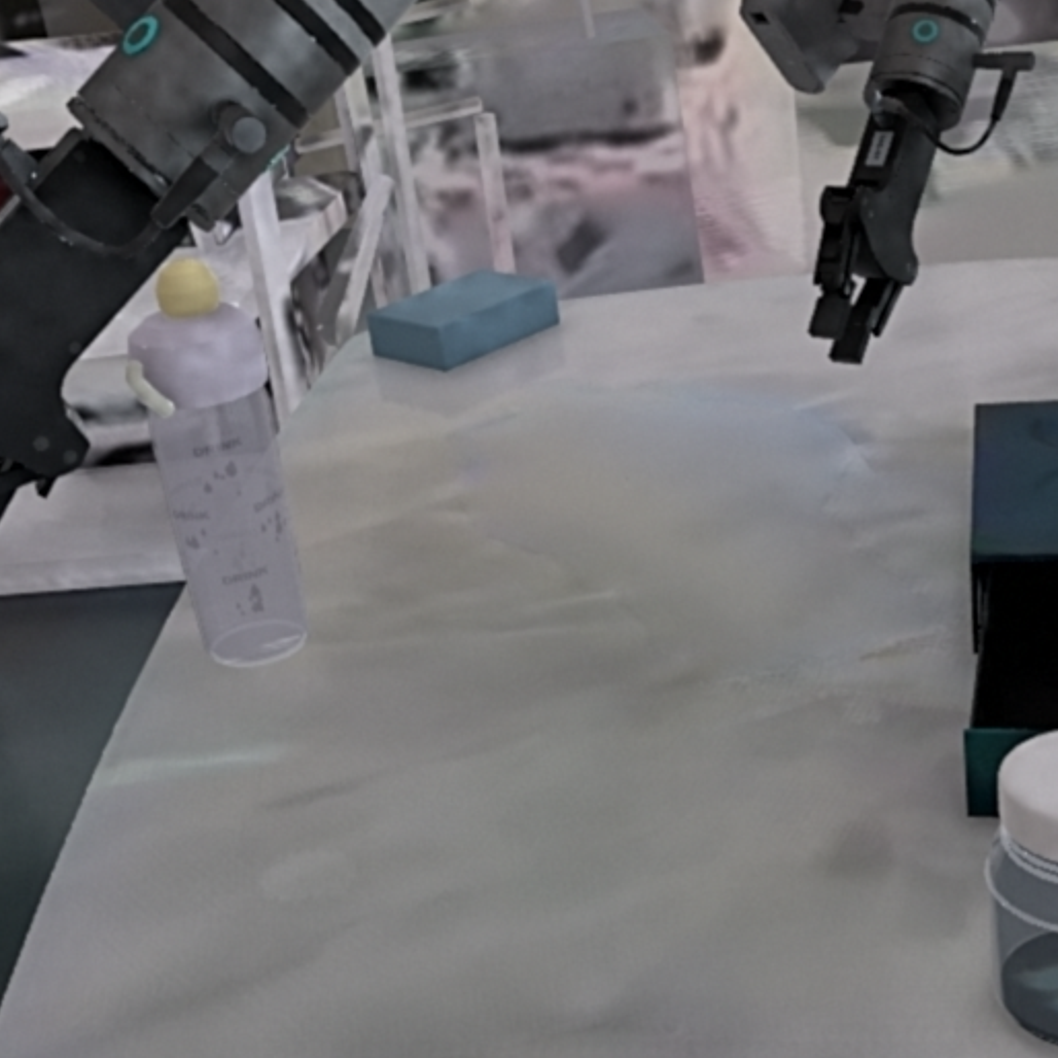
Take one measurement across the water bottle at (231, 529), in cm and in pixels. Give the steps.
Actual size ≈ 6.8 cm
Opposite edges: (175, 541), (292, 518)
Size in the image = √((292 − 175)² + (541 − 518)²) = 119 px
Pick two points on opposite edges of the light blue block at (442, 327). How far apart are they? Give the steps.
Actual size ≈ 16.7 cm
Opposite edges: (372, 355), (555, 284)
Size in the image = √((555 − 372)² + (355 − 284)²) = 196 px
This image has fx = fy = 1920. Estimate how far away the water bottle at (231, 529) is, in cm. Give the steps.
Distance from the camera = focal length × actual size ÷ size in the image = 1920 × 6.8 ÷ 119 = 109.7 cm
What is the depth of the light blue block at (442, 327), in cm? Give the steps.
Distance from the camera = focal length × actual size ÷ size in the image = 1920 × 16.7 ÷ 196 = 163.6 cm
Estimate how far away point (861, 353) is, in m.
1.048
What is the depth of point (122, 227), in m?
0.579
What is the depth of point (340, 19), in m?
0.562
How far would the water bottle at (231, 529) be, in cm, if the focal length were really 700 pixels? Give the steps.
Distance from the camera = focal length × actual size ÷ size in the image = 700 × 6.8 ÷ 119 = 40.0 cm
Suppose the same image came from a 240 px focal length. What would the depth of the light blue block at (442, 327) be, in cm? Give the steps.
Distance from the camera = focal length × actual size ÷ size in the image = 240 × 16.7 ÷ 196 = 20.4 cm
